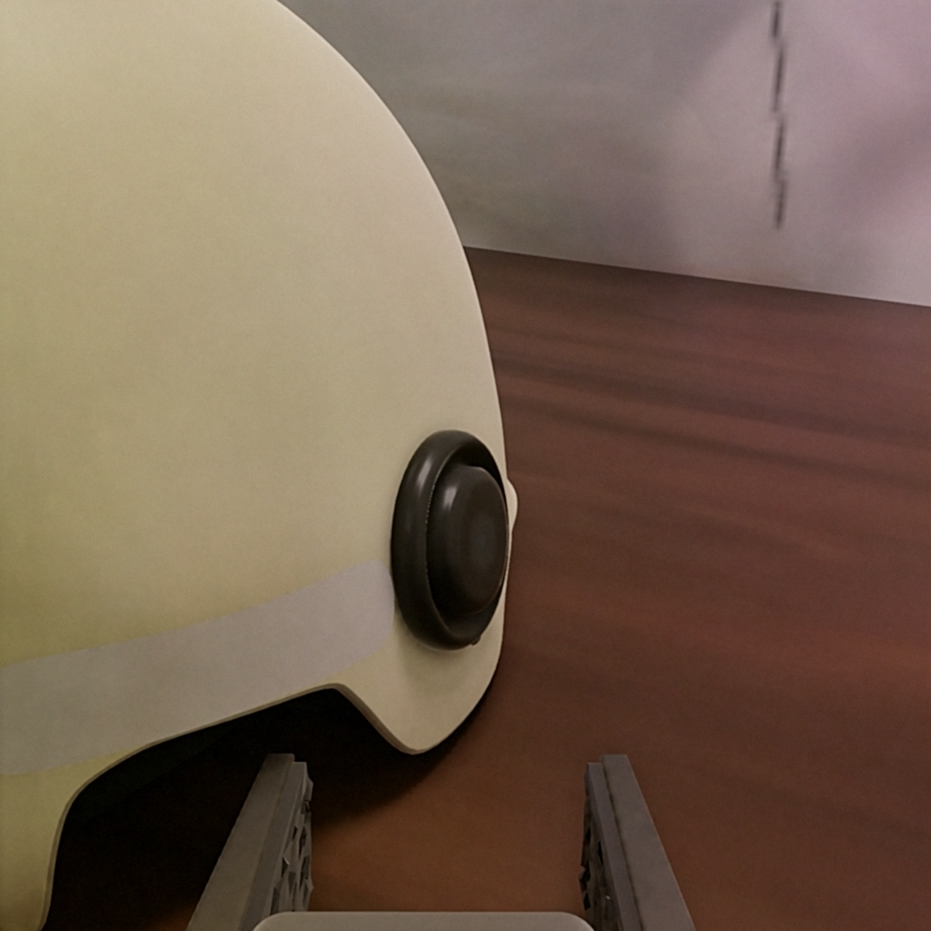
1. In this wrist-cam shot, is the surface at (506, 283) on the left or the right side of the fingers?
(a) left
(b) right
(b)
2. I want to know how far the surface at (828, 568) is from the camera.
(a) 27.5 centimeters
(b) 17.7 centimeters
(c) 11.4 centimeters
(a)
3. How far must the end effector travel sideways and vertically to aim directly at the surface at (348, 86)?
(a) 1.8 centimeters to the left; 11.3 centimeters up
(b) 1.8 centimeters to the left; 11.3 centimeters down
(a)
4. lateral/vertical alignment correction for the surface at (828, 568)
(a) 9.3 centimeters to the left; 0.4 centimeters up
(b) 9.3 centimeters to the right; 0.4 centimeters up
(b)
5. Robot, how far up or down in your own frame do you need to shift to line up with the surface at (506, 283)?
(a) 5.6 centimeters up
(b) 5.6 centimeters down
(a)
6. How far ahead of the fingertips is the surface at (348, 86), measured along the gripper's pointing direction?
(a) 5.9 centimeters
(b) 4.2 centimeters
(a)
